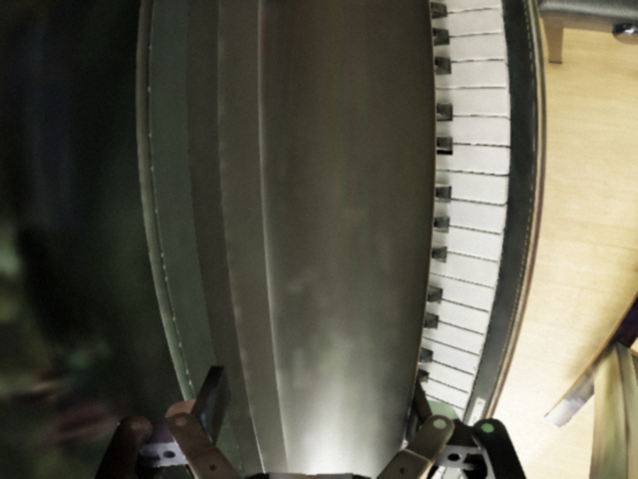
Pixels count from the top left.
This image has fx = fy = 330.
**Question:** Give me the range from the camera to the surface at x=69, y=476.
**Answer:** 0.248 meters or so.

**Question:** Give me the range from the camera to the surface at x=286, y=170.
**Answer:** 0.114 meters or so.

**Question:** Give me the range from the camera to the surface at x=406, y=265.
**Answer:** 0.101 meters or so.

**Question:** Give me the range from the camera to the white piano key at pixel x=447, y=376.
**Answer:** 0.300 meters or so.

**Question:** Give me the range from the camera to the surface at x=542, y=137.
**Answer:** 0.258 meters or so.

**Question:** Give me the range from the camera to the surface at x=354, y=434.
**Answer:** 0.125 meters or so.

